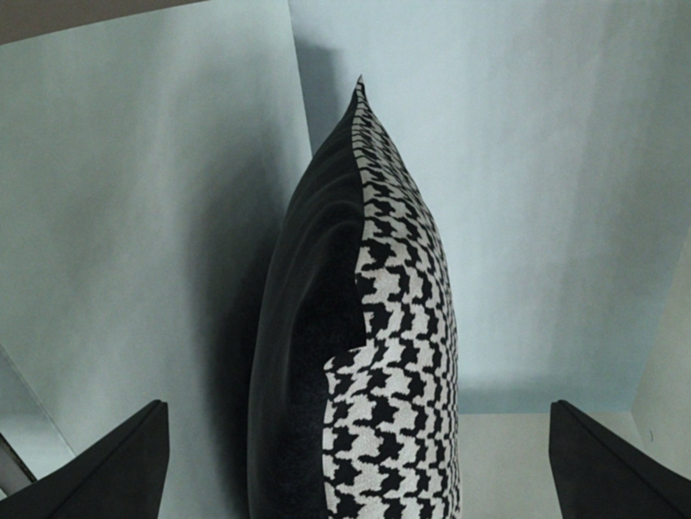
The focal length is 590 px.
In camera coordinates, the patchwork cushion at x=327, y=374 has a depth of 17.7 cm.
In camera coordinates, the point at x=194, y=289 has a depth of 27.6 cm.
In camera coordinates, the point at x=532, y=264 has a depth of 71.8 cm.
